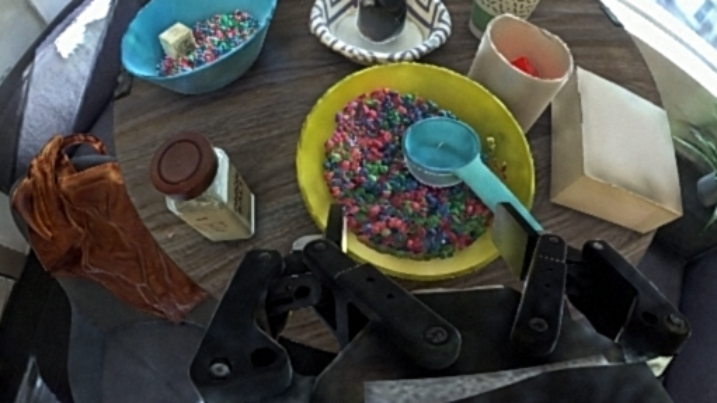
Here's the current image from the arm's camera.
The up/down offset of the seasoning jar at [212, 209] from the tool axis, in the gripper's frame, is 0.7 inches down.
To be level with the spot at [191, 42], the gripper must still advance 9.2 inches.
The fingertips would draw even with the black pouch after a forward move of 8.8 inches.
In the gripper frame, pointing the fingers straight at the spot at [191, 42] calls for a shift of 8.5 inches left and 4.1 inches up.
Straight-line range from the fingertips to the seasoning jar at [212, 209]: 5.3 inches.
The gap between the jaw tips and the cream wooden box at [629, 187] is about 8.6 inches.
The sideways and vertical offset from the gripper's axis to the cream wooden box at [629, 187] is 8.2 inches right and 0.6 inches down.
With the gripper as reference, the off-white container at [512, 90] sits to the right.
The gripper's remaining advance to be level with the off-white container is 4.3 inches.
